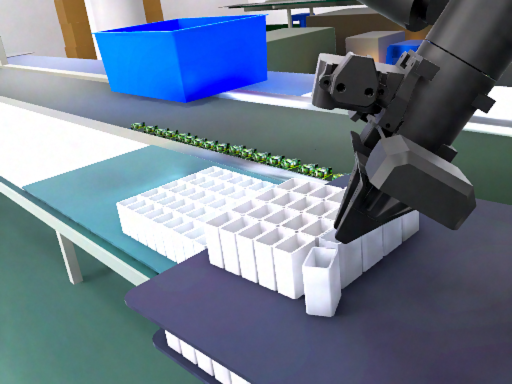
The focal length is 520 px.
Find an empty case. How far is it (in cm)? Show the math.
Pixel: (321, 302)
Opposite edges: (319, 247), (324, 315)
Size in the image = sqrt((324 - 319)^2 + (315 - 247)^2) = 68 px
True size: about 6.0 cm
Distance from the camera = focal length * true size / size in the image = 520 * 6.0 / 68 = 45.9 cm
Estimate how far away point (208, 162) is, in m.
1.056
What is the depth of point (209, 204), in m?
0.731
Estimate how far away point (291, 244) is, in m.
0.499
